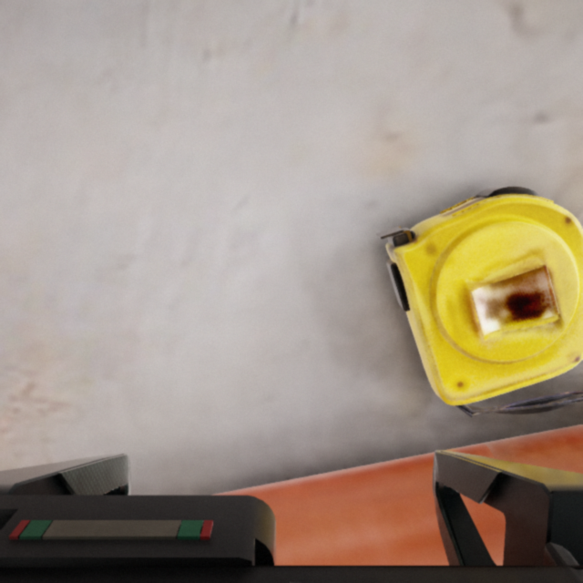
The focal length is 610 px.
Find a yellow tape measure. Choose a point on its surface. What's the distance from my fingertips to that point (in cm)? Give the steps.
Where the fingertips would meet: at (284, 476), depth ~ 19.5 cm
Yellow tape measure: at (516, 265), depth ~ 23.8 cm
Ahead = object depth - fingertip depth = 23.8 - 19.5 = 4.3 cm
Right of the fingertips ~ 9.0 cm
Down from the fingertips ~ -6.9 cm
Distance = sqrt(ahead**2 + right**2 + down**2) = sqrt(4.3**2 + 9.0**2 + (-6.9)**2) = 12.1 cm
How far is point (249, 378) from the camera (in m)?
0.291
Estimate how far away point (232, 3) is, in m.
0.262
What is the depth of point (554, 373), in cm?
24.9
